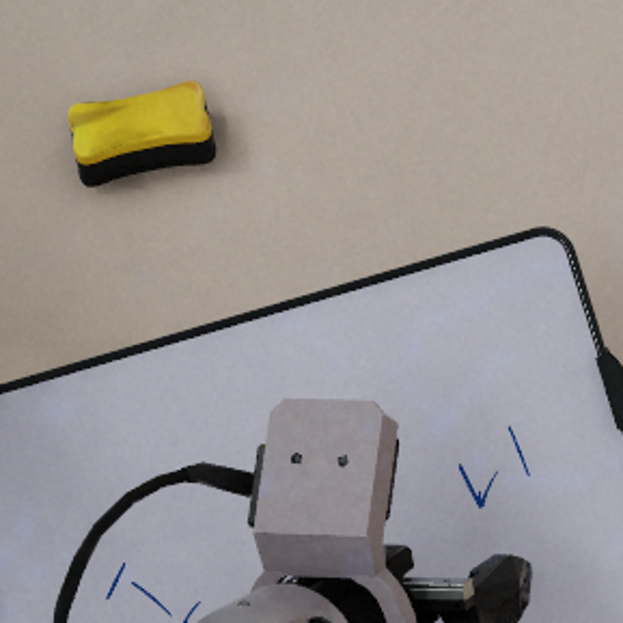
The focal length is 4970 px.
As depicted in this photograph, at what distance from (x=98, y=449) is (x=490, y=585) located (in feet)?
0.733

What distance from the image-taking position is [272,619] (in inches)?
73.85

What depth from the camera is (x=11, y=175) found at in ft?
7.765

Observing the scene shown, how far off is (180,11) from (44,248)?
16.0cm

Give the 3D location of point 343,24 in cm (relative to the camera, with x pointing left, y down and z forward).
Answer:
(-1.6, -13.9, 240.6)

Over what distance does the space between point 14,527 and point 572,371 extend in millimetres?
248

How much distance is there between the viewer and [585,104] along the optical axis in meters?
2.352

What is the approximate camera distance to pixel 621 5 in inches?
94.16

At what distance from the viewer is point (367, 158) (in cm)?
234.6

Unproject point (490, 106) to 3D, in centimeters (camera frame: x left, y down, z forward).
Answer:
(-8.5, -9.7, 235.9)

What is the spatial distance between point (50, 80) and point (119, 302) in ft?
0.494

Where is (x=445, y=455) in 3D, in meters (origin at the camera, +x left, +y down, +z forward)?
(-0.057, 0.062, 2.126)

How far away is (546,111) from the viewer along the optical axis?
2.352 metres

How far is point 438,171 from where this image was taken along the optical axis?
2335 millimetres

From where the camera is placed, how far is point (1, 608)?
2107mm

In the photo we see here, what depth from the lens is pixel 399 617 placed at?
1925 millimetres

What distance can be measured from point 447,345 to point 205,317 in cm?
19.4
